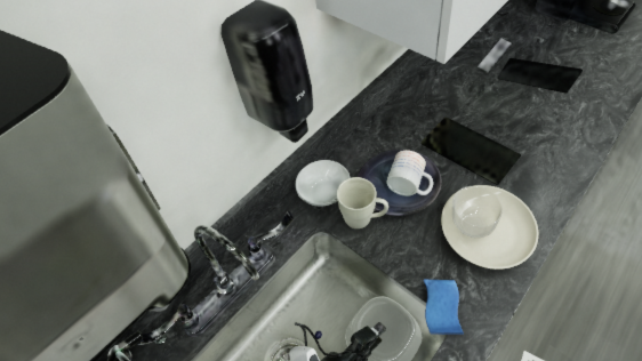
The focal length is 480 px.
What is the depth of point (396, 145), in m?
1.379
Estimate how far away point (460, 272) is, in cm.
110.6
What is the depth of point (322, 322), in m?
1.179
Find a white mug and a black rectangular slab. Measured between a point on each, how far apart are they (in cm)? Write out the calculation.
White mug: at (414, 162), depth ≈ 122.5 cm
Black rectangular slab: at (490, 168), depth ≈ 129.9 cm
Difference in the image plane ≈ 21.9 cm
Depth difference = 129.9 - 122.5 = 7.4 cm
Straight-line distance = √(difference in the image plane² + depth difference²) = √(21.9² + 7.4²) = 23.1 cm
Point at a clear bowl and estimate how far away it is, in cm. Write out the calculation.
Position in the image: (467, 213)
Edge pixels: (477, 186), (477, 237)
Size in pixels = 237 - 186 = 51 px
Real size ≈ 12.3 cm
Distance from the camera = focal length × real size / size in pixels = 480 × 12.3 / 51 = 115.8 cm
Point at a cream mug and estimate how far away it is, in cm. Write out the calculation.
Position in the image: (362, 194)
Edge pixels: (346, 179), (370, 218)
Size in pixels = √((370 - 346)² + (218 - 179)²) = 46 px
Real size ≈ 10.9 cm
Distance from the camera = focal length × real size / size in pixels = 480 × 10.9 / 46 = 113.7 cm
